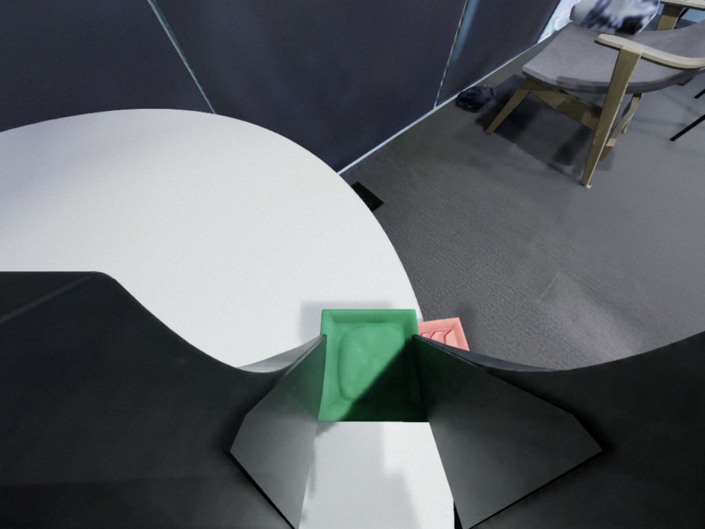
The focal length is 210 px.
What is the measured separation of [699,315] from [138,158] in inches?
81.66

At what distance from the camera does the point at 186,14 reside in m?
0.531

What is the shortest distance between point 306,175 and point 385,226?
88.3 cm

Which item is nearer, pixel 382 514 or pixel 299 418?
pixel 299 418

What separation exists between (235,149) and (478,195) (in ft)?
4.371

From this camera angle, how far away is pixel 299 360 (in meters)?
0.064

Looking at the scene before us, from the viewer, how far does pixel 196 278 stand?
0.257 meters

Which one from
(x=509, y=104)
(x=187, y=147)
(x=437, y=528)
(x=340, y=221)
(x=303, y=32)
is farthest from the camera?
(x=509, y=104)

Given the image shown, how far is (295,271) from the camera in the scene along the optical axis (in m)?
0.259

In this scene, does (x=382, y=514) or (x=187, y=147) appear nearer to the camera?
(x=382, y=514)

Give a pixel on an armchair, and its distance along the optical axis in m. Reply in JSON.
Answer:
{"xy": [595, 67], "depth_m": 1.103}

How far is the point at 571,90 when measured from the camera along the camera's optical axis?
1076 mm

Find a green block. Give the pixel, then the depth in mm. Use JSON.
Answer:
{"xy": [385, 378], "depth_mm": 105}

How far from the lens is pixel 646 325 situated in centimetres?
92.4

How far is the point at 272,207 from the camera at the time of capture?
0.988 ft

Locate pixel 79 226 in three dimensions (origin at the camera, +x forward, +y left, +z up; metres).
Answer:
(0.292, 0.388, 0.054)

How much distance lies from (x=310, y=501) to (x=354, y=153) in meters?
1.472

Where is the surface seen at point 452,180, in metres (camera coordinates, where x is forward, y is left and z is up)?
(1.303, -0.635, 0.530)

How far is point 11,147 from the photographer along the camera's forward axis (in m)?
0.365
